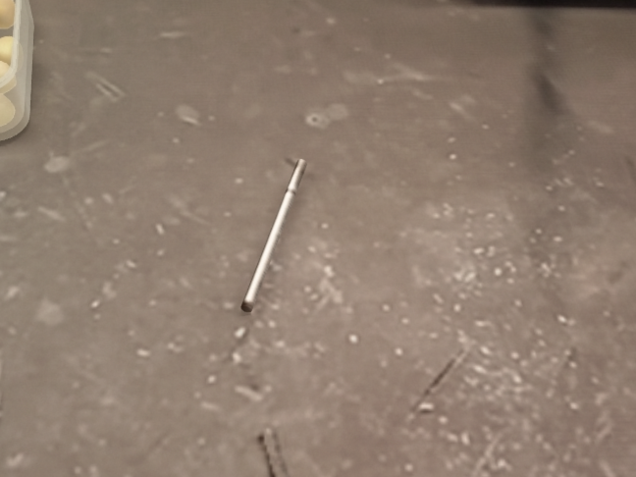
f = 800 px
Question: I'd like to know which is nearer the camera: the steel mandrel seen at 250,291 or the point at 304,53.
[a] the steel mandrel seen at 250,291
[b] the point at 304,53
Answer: a

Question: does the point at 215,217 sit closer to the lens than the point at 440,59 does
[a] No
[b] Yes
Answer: b

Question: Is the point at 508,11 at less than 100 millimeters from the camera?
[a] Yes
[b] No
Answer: b

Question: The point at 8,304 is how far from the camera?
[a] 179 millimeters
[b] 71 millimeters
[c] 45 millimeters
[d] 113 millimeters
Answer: a

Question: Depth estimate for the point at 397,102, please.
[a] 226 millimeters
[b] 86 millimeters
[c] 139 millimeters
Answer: a

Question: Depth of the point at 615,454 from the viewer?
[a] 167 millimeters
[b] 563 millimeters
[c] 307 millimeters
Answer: a

